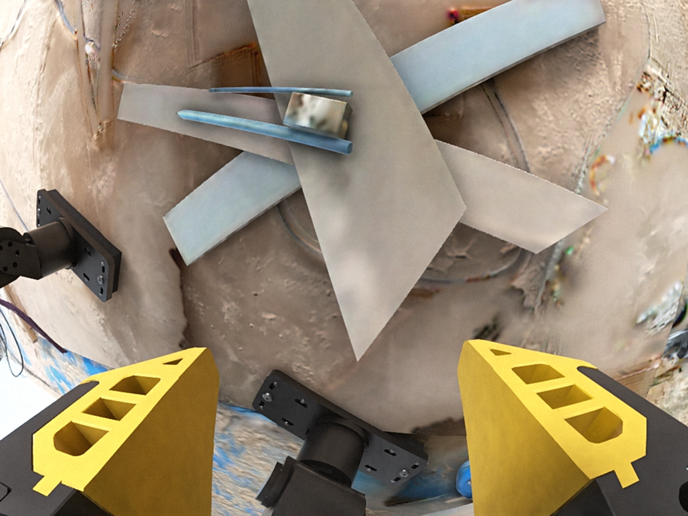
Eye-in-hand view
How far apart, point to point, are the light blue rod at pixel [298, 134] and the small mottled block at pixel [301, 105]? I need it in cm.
approximately 2 centimetres

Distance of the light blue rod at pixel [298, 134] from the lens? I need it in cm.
approximately 18 centimetres

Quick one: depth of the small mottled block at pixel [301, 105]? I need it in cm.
approximately 17 centimetres

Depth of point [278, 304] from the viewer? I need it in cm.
approximately 31 centimetres

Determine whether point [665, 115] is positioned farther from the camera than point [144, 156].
no

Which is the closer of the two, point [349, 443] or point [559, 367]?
point [559, 367]

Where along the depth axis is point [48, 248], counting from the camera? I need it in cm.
approximately 30 centimetres

